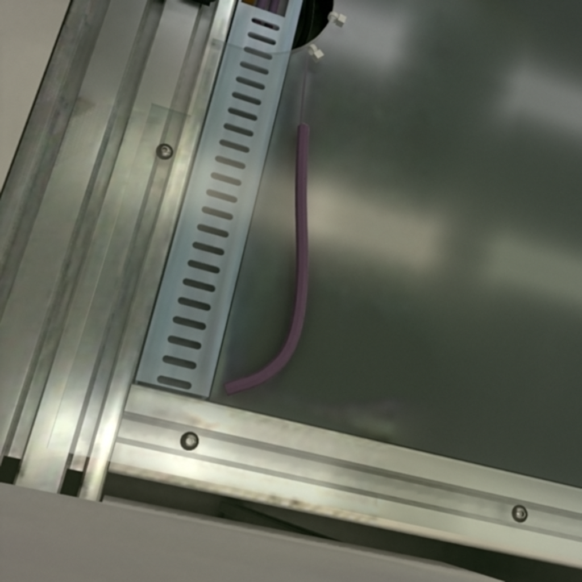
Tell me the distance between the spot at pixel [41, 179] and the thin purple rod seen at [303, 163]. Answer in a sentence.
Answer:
A string stretched from the spot at pixel [41, 179] to the thin purple rod seen at [303, 163] would measure 0.145 metres.
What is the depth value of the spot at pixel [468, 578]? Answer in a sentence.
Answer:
Measured from the camera, the spot at pixel [468, 578] is 0.325 metres away.
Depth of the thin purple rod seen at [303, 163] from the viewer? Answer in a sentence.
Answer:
The range from the camera to the thin purple rod seen at [303, 163] is 0.379 metres.
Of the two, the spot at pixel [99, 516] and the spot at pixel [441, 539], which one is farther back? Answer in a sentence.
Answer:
Of the spot at pixel [99, 516] and the spot at pixel [441, 539], the one farther from the camera is the spot at pixel [441, 539].
